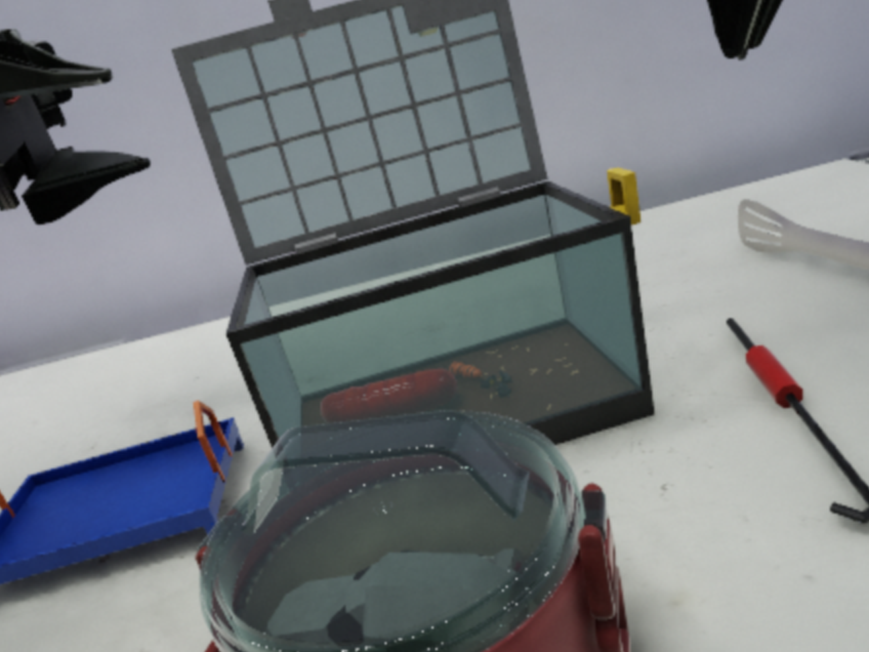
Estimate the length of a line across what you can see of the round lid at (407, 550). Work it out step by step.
Real size ≈ 14.5 cm
Opposite edges: (199, 574), (604, 529)
Size in the image = sqrt((604 - 199)^2 + (574 - 529)^2) = 407 px
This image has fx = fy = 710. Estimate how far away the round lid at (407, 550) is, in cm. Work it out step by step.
Depth = focal length * real size / size in the image = 710 * 14.5 / 407 = 25.3 cm
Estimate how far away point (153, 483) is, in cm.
48.2
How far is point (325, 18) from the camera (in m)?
0.467
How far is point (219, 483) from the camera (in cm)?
45.1
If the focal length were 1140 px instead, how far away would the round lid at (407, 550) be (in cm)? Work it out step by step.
Depth = focal length * real size / size in the image = 1140 * 14.5 / 407 = 40.6 cm
